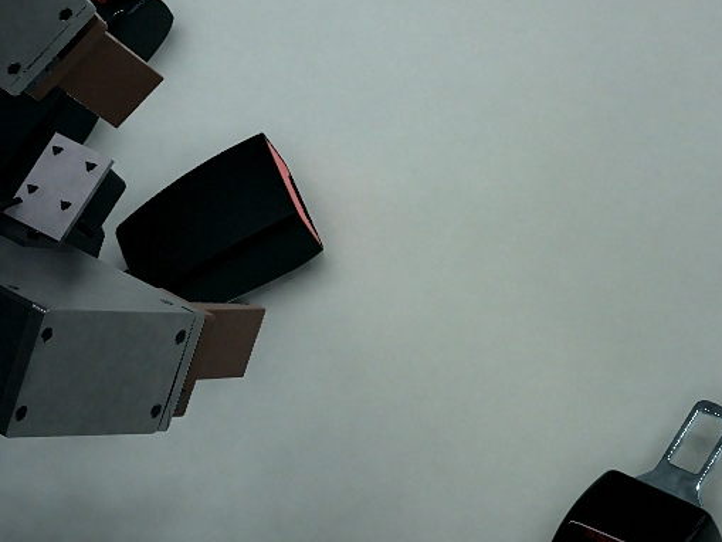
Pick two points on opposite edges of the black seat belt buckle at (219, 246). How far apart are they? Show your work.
Real size ≈ 5.4 cm
Edge pixels: (183, 174), (243, 294)
Apparent size = √((243 − 183)² + (294 − 174)²) = 134 px
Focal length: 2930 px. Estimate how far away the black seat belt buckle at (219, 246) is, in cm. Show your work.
Distance = focal length × real size ÷ apparent size = 2930 × 5.4 ÷ 134 = 118.1 cm
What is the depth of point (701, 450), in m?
1.075
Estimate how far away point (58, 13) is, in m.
1.040
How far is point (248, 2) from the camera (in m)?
1.253
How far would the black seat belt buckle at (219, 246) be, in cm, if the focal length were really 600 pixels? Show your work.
Distance = focal length × real size ÷ apparent size = 600 × 5.4 ÷ 134 = 24.2 cm
